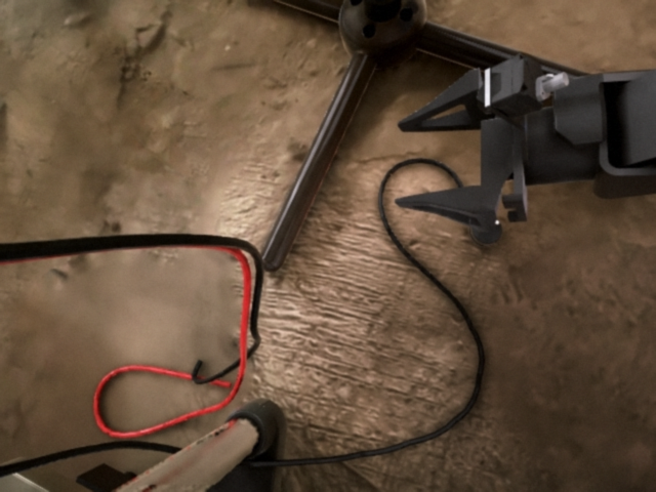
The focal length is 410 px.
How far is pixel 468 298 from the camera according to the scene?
0.468m

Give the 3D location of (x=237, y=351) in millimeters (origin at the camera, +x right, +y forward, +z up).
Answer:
(-113, 512, -131)

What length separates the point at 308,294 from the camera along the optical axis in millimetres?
506

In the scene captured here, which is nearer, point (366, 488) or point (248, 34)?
point (366, 488)

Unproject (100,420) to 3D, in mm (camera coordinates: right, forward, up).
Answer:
(-291, 528, -224)

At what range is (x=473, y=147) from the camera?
49.3cm

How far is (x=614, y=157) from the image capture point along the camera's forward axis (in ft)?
0.910

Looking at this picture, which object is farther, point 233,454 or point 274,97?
point 274,97

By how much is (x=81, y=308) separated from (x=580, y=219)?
63.9cm

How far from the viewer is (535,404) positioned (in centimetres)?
43.9

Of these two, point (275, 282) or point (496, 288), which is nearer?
point (496, 288)

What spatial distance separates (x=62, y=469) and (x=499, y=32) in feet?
2.582

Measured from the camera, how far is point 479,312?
1.523 ft

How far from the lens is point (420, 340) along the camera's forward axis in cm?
47.2

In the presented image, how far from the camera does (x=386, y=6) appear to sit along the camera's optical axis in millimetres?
454

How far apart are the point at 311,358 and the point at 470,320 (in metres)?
0.190

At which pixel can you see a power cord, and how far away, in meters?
(397, 242), 0.484 meters

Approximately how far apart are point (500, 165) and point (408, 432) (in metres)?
0.315
